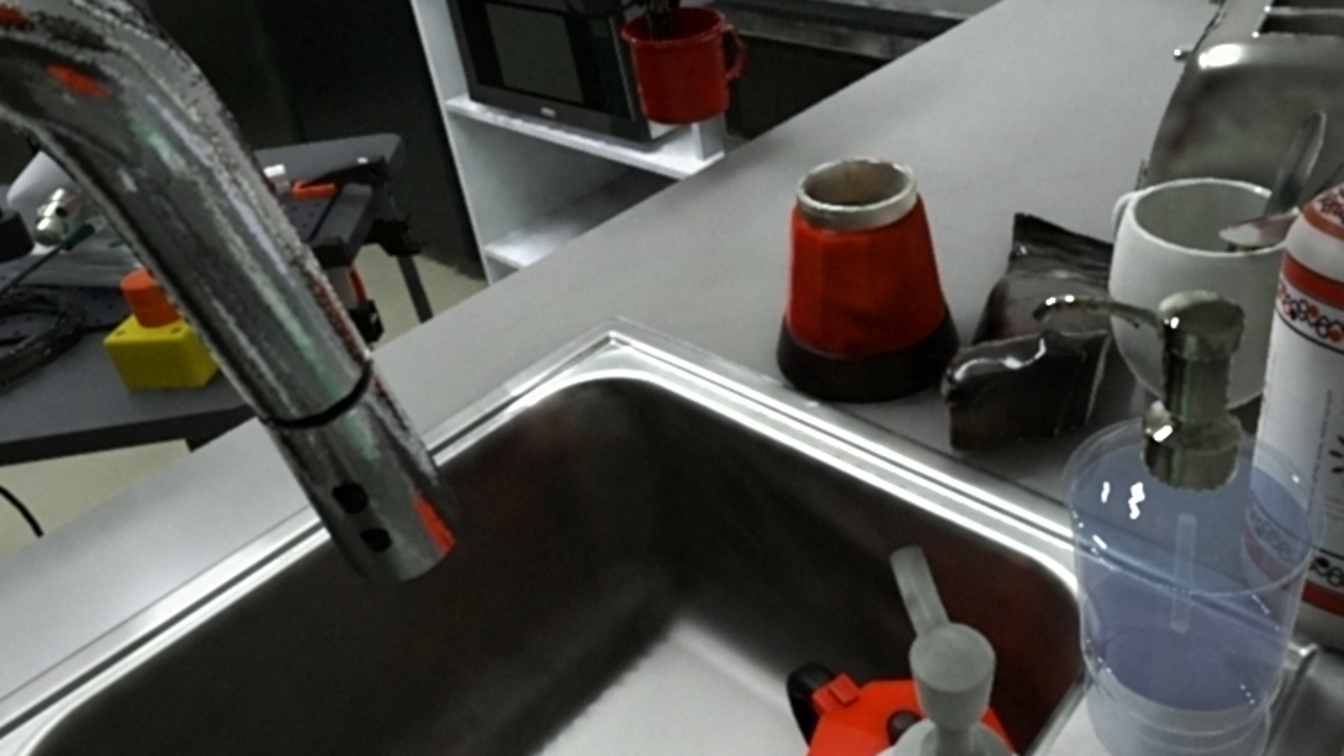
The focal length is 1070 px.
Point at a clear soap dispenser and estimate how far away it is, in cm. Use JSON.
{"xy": [1248, 530], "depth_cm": 34.9}
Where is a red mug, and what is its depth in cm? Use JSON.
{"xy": [672, 90], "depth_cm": 93.3}
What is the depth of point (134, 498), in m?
0.622
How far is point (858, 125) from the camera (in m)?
1.000
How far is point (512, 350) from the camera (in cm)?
72.1
